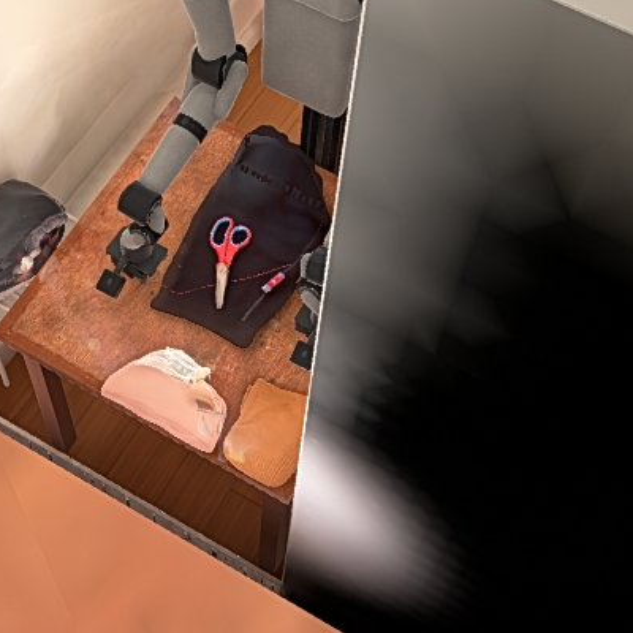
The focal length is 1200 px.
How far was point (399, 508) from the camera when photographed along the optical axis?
1.87m

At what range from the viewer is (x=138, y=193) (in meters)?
2.05

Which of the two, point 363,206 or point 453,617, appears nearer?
point 363,206

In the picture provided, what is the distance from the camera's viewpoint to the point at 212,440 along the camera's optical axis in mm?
2127

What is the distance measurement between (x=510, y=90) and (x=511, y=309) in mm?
321

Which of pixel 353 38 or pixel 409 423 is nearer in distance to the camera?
pixel 409 423

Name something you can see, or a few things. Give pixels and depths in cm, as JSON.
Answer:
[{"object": "dark garment", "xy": [272, 197], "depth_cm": 241.6}, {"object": "pink pouch", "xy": [190, 404], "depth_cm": 211.2}, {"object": "translucent plastic bag", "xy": [162, 360], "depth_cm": 214.4}]

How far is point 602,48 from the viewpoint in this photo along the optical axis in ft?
3.02

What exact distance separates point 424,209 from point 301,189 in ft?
4.08

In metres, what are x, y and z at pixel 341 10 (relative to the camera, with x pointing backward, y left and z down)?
(-1.860, -0.038, -0.476)

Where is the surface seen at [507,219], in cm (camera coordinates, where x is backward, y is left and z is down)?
(-115.1, -18.1, -9.3)

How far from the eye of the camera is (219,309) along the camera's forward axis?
7.497 feet

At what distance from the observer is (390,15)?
1008 millimetres

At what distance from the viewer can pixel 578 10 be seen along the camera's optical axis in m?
0.90

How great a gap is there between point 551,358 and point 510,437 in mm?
220

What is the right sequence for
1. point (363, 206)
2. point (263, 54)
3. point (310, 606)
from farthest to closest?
point (310, 606), point (263, 54), point (363, 206)

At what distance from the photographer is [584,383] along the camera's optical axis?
1313mm

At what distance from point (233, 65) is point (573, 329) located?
3.357 feet
